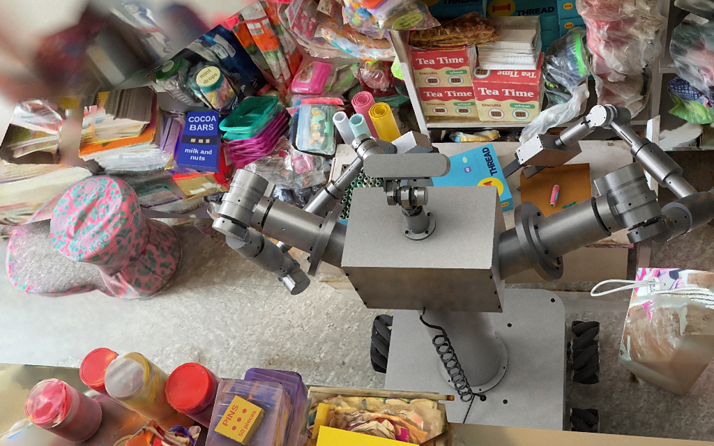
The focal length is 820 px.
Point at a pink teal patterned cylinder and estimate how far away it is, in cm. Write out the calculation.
Pixel: (114, 217)
Edge pixels: (67, 190), (164, 287)
Span in the image = √((164 - 67)² + (287 - 190)²) = 137 px
Actual span ≈ 48.2 cm
Distance = focal length · actual span / span in the image = 820 · 48.2 / 137 = 288.5 cm
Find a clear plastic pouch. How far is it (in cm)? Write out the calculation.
Pixel: (317, 137)
Edge pixels: (315, 152), (323, 97)
Span in the image = √((323 - 315)² + (152 - 97)²) = 56 px
Actual span ≈ 17.1 cm
Distance = focal length · actual span / span in the image = 820 · 17.1 / 56 = 250.4 cm
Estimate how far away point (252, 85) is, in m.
2.783
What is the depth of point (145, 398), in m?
1.646
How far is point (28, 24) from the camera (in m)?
2.800
